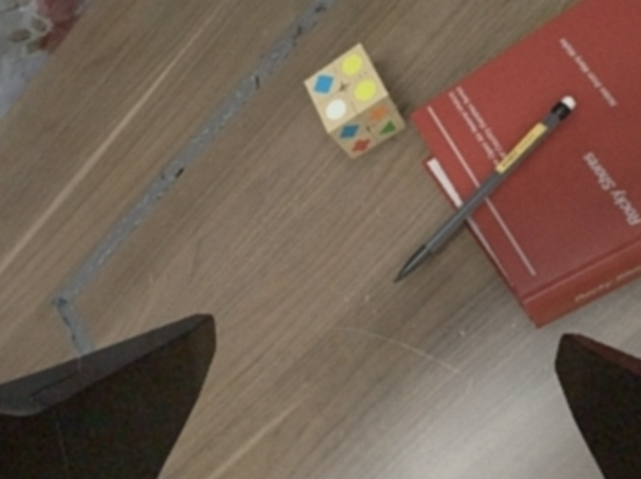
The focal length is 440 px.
Width-wise, the puzzle cube comes in at 4.9 cm.
Of the puzzle cube and the mechanical pencil, the camera is farther from the puzzle cube.
